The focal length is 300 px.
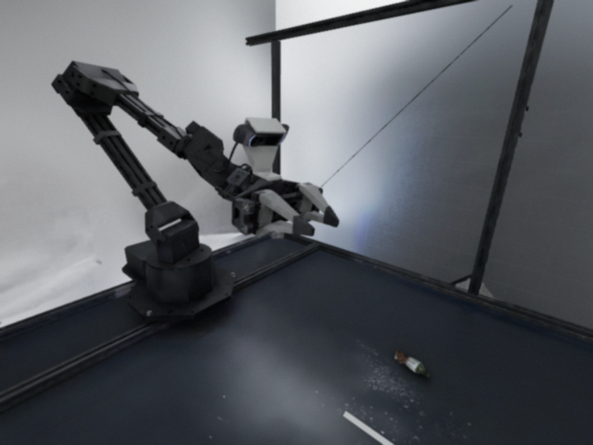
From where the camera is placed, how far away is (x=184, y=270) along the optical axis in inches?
21.79

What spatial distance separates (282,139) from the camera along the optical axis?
45.3cm

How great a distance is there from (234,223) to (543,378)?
536mm

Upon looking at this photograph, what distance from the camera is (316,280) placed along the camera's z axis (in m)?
0.742

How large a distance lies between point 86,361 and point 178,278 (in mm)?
180

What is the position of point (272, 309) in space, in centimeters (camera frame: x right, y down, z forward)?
(-5.1, 18.3, 62.8)

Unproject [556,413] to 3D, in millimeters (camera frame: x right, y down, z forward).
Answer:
(360, 265, 414)

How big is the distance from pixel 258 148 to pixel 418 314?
1.534 feet

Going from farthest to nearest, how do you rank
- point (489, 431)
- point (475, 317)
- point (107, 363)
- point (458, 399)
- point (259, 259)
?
1. point (259, 259)
2. point (475, 317)
3. point (107, 363)
4. point (458, 399)
5. point (489, 431)

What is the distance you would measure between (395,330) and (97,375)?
0.510m

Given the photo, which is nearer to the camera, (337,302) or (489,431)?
(489,431)

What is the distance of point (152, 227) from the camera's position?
53.4cm

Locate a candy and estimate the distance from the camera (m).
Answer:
(407, 360), 0.485 m

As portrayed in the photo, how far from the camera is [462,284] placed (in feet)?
2.240

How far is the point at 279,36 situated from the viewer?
82.4cm

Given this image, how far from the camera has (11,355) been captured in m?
0.494

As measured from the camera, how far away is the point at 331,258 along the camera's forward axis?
0.864 metres

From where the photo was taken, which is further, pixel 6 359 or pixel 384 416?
pixel 6 359
